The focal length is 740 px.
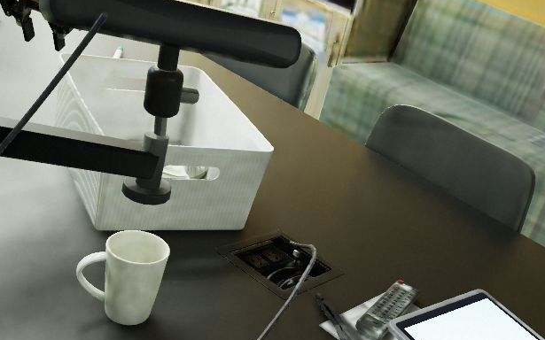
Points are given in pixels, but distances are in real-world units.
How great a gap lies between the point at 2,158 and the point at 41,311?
17.53 inches

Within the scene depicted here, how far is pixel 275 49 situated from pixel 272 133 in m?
1.255

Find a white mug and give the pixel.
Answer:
[132,279]

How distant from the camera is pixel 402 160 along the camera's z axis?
1835mm

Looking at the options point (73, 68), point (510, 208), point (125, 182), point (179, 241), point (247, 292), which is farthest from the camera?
point (510, 208)

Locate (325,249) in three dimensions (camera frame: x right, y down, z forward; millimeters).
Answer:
(95, 142, 1321)

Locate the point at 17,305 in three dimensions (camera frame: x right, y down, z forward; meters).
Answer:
(-0.334, 0.179, 0.981)

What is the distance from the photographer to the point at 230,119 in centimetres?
139.8

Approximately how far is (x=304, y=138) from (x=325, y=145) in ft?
0.178

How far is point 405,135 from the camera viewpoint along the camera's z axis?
183.1 cm

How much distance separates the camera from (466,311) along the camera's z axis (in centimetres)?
111.4

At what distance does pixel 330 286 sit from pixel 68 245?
16.50 inches

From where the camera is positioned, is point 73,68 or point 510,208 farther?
point 510,208

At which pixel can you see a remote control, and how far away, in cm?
(400, 298), 118.9 cm

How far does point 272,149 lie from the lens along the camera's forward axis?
1246 millimetres

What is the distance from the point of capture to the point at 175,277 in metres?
1.127

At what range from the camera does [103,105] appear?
147.8 cm

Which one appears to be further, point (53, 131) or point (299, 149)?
point (299, 149)

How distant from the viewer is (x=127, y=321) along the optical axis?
989mm
